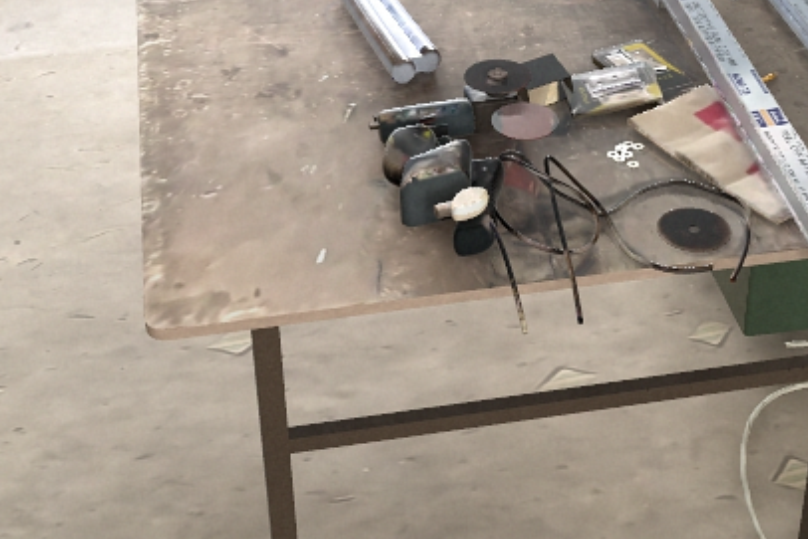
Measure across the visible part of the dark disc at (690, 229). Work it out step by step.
True span ≈ 10.1 cm
Endpoints: (657, 229), (729, 229)
Apparent span = 729 - 657 = 72 px
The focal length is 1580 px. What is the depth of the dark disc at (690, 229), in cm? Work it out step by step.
Depth = focal length · true span / apparent span = 1580 · 10.1 / 72 = 221.6 cm
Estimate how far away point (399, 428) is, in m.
2.437
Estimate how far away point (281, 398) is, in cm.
236.4
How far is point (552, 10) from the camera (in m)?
2.793
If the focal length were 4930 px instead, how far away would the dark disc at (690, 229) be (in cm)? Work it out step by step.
Depth = focal length · true span / apparent span = 4930 · 10.1 / 72 = 691.6 cm
